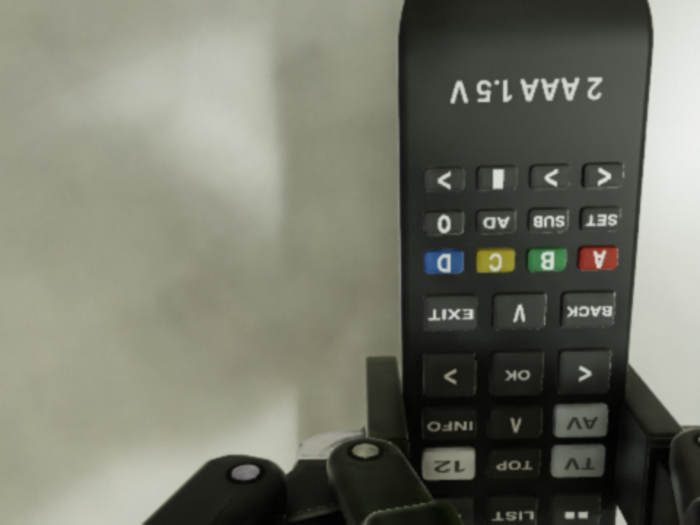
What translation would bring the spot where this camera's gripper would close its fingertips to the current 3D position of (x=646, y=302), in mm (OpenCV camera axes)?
(44, -18, 28)

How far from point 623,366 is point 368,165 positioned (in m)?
0.08

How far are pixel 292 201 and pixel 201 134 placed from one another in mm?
27

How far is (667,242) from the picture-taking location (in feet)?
0.63

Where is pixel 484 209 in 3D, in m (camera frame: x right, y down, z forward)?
(0.023, -0.009, 0.132)

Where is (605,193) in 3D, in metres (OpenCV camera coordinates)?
(0.044, -0.012, 0.131)

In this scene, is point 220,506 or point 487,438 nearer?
point 220,506

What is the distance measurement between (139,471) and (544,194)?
0.470ft

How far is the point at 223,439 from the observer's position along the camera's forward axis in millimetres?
213

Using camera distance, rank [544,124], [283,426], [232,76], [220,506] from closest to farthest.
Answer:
[220,506]
[544,124]
[232,76]
[283,426]

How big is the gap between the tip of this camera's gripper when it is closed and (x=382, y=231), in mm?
51

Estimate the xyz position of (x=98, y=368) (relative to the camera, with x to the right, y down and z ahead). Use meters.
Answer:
(-0.067, 0.028, 0.209)

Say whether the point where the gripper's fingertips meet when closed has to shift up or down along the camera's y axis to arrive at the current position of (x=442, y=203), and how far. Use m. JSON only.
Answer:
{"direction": "up", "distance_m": 0.039}

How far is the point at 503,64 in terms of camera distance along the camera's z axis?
4.94 inches

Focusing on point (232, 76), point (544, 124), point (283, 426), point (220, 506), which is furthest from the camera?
point (283, 426)

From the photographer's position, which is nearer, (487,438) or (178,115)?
(487,438)

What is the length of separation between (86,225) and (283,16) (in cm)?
7.2

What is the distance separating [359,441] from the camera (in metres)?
0.12

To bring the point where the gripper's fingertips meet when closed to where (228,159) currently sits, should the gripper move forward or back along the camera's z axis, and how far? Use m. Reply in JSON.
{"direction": "forward", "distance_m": 0.024}

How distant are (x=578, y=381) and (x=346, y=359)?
0.254 feet

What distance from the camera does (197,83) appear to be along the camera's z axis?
0.615 feet

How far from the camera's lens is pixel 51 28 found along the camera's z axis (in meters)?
0.19

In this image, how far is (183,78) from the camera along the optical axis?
18.7 centimetres

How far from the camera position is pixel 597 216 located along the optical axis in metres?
0.13

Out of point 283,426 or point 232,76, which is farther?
point 283,426

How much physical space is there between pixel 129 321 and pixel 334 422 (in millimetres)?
61

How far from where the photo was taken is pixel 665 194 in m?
0.19
